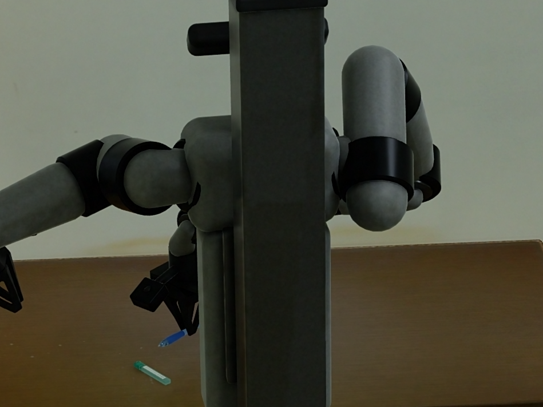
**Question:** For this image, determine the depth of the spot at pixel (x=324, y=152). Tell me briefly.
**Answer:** 281 centimeters or so.

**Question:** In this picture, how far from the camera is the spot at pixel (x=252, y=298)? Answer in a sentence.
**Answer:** It's about 287 centimeters away.

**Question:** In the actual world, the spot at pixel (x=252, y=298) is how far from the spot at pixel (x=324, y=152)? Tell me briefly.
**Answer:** Somewhere around 21 centimeters.

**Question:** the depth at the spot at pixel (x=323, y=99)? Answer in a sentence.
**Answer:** I'd estimate 278 centimeters.

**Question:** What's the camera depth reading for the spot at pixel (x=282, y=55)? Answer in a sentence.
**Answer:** I'd say 274 centimeters.

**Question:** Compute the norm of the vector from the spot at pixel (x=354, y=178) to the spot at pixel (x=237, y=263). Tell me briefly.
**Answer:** 19 centimeters

